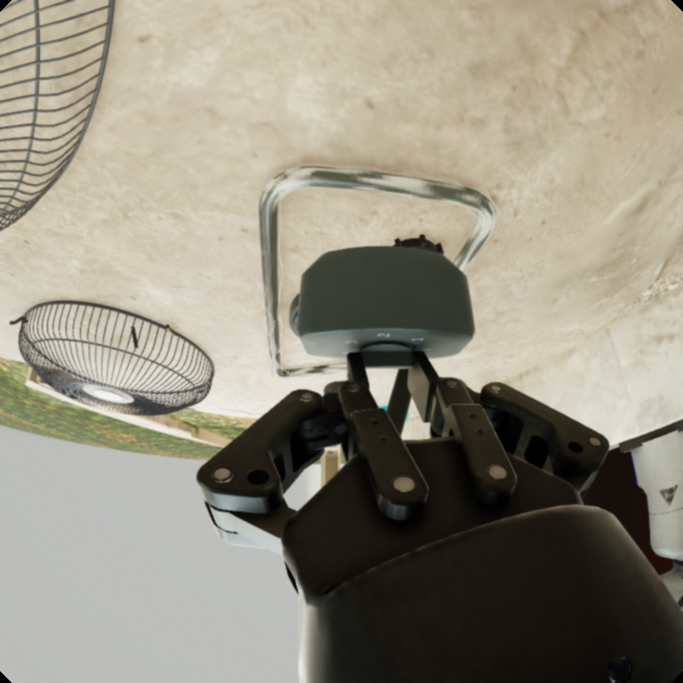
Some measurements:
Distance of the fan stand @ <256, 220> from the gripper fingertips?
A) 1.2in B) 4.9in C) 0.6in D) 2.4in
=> B) 4.9in
